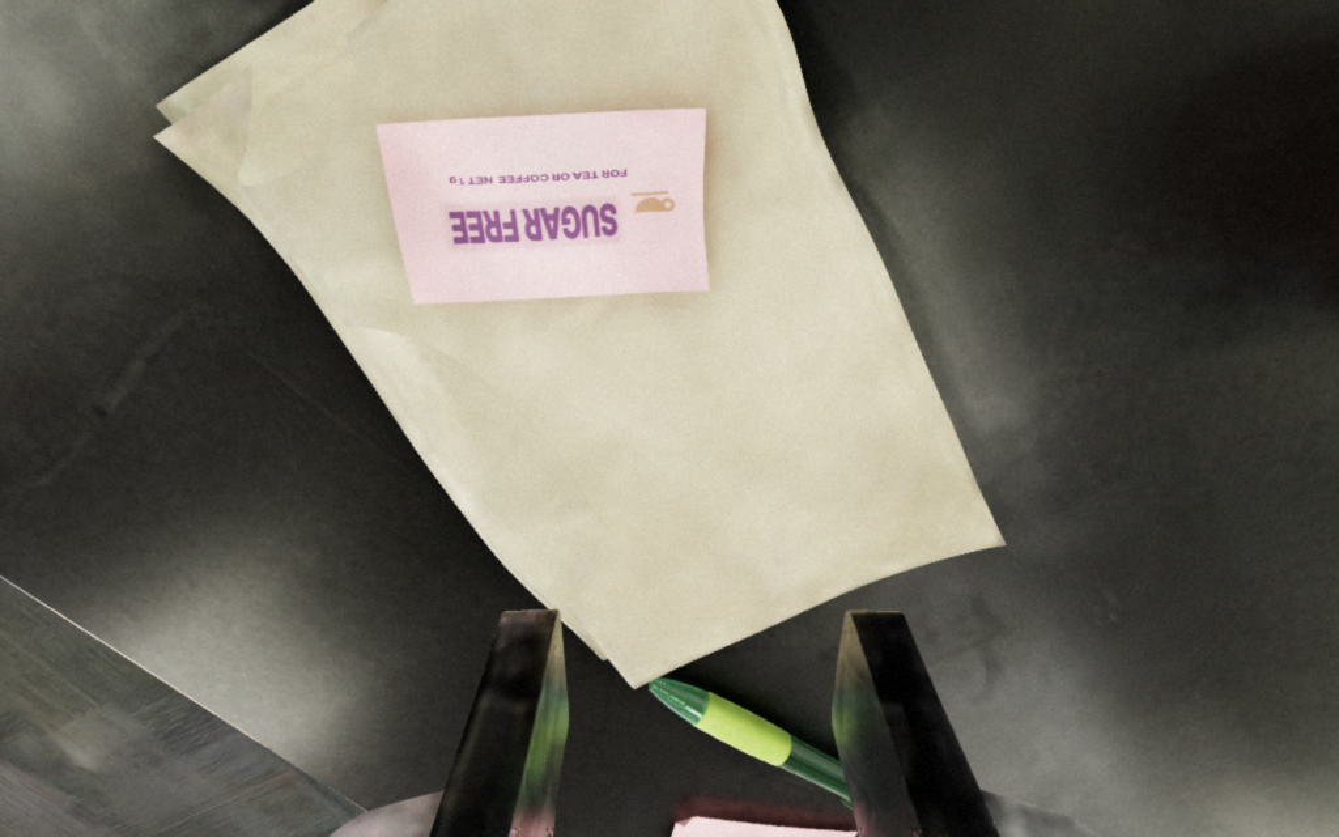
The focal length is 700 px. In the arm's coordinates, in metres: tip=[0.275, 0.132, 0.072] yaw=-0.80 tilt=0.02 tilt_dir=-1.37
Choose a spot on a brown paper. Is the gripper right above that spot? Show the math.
Brown paper: pixel (800, 375)
Spot straight below the gripper: (683, 422)
Gap right in the picture ≈ 0.027 m
Gap up in the picture ≈ 0.012 m
Picture right, in the arm's axes = (cos(yaw), sin(yaw)) = (cos(-0.80), sin(-0.80)) = (0.697, -0.717)
Picture up, in the arm's axes = (-sin(yaw), cos(yaw)) = (0.717, 0.697)
Move = gap right × picture right + gap up × picture up = 0.027 × (0.697, -0.717) + 0.012 × (0.717, 0.697) = (0.027, -0.011) m
Goal = tip + move = (0.275, 0.132) + (0.027, -0.011) = (0.302, 0.121) m
Distance to move = √(0.027² + (-0.011)²) = 0.029 m
Lined up (within 0.02 m)? 0.029 ≥ 0.02, so no
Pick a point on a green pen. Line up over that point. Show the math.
Green pen: pixel (825, 768)
Spot straight below the gripper: (683, 422)
Gap right in the picture ≈ 0.046 m
Gap up in the picture ≈ -0.117 m
Picture right, in the arm's axes = (cos(yaw), sin(yaw)) = (cos(-0.80), sin(-0.80)) = (0.697, -0.717)
Picture up, in the arm's axes = (-sin(yaw), cos(yaw)) = (0.717, 0.697)
Move = gap right × picture right + gap up × picture up = 0.046 × (0.697, -0.717) + (-0.117) × (0.717, 0.697) = (-0.052, -0.115) m
Goal = tip + move = (0.275, 0.132) + (-0.052, -0.115) = (0.223, 0.017) m
Distance to move = √((-0.052)² + (-0.115)²) = 0.126 m
Lined up before the move (within 0.02 m)? 0.126 ≥ 0.02, so no
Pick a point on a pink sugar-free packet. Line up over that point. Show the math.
Pink sugar-free packet: pixel (627, 190)
Spot straight below the gripper: (683, 422)
Gap right in the picture ≈ -0.011 m
Gap up in the picture ≈ 0.053 m
Picture right, in the arm's axes = (cos(yaw), sin(yaw)) = (cos(-0.80), sin(-0.80)) = (0.697, -0.717)
Picture up, in the arm's axes = (-sin(yaw), cos(yaw)) = (0.717, 0.697)
Move = gap right × picture right + gap up × picture up = -0.011 × (0.697, -0.717) + 0.053 × (0.717, 0.697) = (0.030, 0.045) m
Goal = tip + move = (0.275, 0.132) + (0.030, 0.045) = (0.305, 0.177) m
Distance to move = √(0.030² + 0.045²) = 0.054 m
Lined up before the move (within 0.02 m)? 0.054 ≥ 0.02, so no
